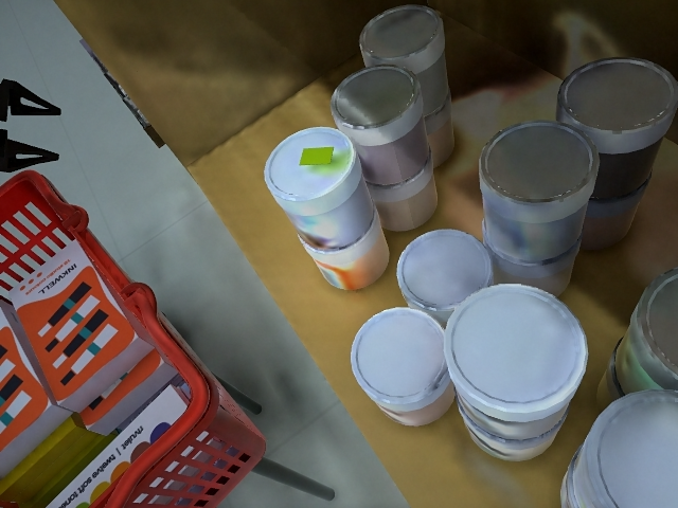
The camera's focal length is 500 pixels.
Q1. camera to the red plastic basket seen at (206, 395) distance pls
I need it in centimetres. No need to be exact.
A1. Roughly 40 centimetres

Q2. camera to the paint jar seen at (417, 377) distance pls
I need it in centimetres. No need to be exact.
A2. Roughly 25 centimetres

Q3. camera to the point at (554, 449) distance pls
I need it in centimetres. No need to be exact.
A3. Roughly 27 centimetres

Q4. camera to the point at (584, 298) distance pls
I need it in centimetres. No need to be exact.
A4. Roughly 30 centimetres

Q5. camera to the point at (452, 83) distance pls
I need it in centimetres. No need to be exact.
A5. Roughly 43 centimetres

Q6. camera to the point at (448, 232) distance pls
I need it in centimetres. No need to be exact.
A6. Roughly 29 centimetres

Q7. From this vantage point, how far off is the point at (320, 323)? I need it in centimetres. No need to be exact.
A7. Roughly 34 centimetres

